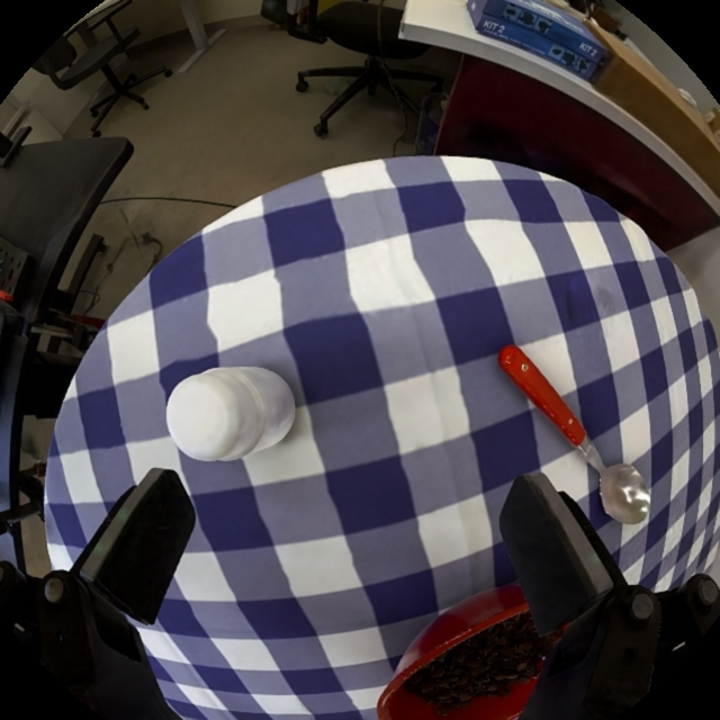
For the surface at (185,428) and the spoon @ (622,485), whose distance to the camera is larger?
The spoon @ (622,485).

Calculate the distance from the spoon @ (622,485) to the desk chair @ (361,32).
48.6 inches.

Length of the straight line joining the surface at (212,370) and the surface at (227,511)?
3.9 inches.

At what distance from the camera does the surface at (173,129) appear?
38.8 inches.

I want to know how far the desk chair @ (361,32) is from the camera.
22.2 inches.

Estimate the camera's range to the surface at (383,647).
5.8 inches.

